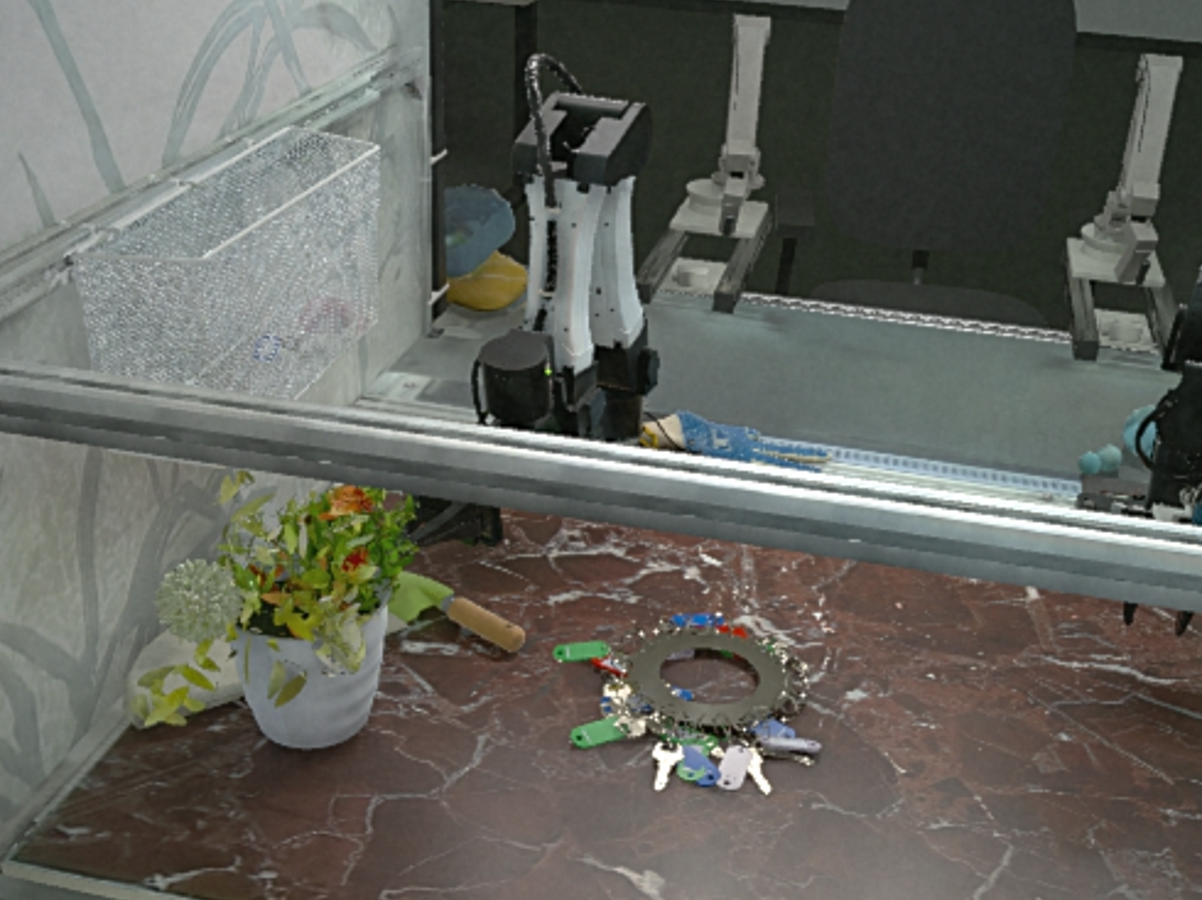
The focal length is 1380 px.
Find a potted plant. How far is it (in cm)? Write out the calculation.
Pixel: (285, 653)
Edges: (174, 568), (384, 631)
Span in pixels = sqrt((384 - 174)**2 + (631 - 568)**2) = 219 px
Physical span ~ 16.2 cm
Depth = focal length * physical span / span in pixels = 1380 * 16.2 / 219 = 102.1 cm
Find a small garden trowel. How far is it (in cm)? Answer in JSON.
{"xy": [432, 594], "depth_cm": 124.6}
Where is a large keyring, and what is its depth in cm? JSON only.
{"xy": [639, 665], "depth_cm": 118.3}
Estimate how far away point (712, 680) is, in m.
1.187
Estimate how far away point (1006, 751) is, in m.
1.123
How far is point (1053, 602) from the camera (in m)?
1.326
